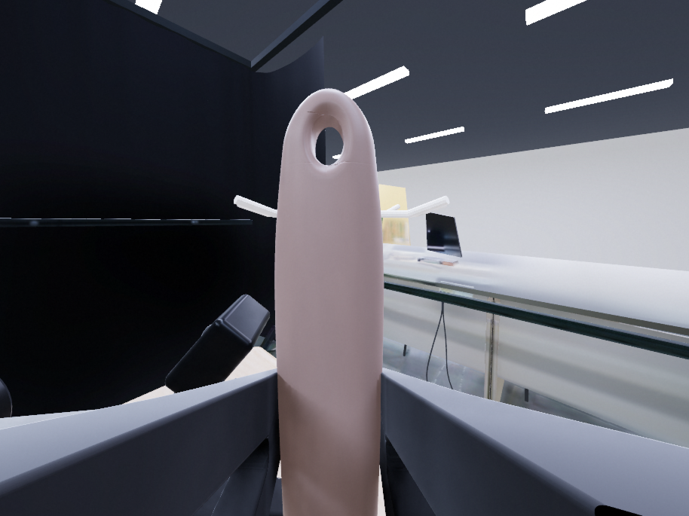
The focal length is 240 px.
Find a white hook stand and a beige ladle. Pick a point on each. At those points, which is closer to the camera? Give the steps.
White hook stand: pixel (426, 208), depth ~ 9.7 cm
Beige ladle: pixel (325, 411), depth ~ 4.5 cm
Depths: 4.5 < 9.7
Closer to the camera: beige ladle
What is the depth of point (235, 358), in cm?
11.3
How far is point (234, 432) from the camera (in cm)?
3.1
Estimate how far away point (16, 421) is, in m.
0.11
